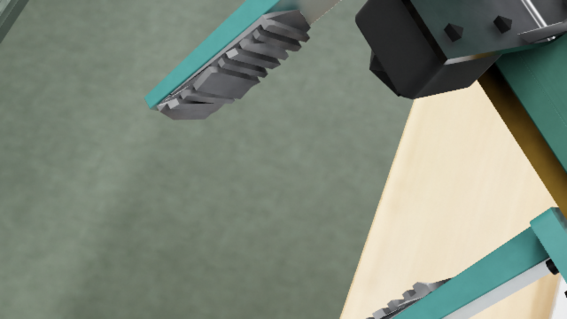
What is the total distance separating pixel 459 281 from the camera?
0.29 m

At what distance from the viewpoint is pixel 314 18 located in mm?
340

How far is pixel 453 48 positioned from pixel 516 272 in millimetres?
62

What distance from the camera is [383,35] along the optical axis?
26.4 centimetres

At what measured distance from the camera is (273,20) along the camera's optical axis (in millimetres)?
325

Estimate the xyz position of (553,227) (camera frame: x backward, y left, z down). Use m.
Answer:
(-0.273, -0.060, 0.015)

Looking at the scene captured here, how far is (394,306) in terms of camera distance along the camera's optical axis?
0.981ft

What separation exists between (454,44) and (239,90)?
0.350 feet

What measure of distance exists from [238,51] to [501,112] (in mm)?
80

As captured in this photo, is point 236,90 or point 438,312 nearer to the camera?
point 438,312

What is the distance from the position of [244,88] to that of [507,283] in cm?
10.1

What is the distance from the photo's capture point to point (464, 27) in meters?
0.26

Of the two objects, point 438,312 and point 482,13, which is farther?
point 438,312

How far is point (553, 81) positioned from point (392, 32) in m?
0.04

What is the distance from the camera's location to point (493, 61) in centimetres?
26.9

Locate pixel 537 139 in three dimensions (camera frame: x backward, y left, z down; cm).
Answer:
(-27.8, -5.8, -0.5)

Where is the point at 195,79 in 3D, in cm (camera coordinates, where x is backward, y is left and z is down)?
(-33.3, 2.4, -2.2)

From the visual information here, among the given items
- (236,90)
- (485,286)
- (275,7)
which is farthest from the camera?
(236,90)

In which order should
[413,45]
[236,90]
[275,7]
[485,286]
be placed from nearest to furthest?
[413,45]
[485,286]
[275,7]
[236,90]

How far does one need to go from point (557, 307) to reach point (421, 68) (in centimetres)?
35.2

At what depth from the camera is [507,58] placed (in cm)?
27.8

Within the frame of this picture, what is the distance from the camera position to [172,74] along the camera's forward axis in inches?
13.22

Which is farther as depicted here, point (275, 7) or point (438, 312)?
point (275, 7)
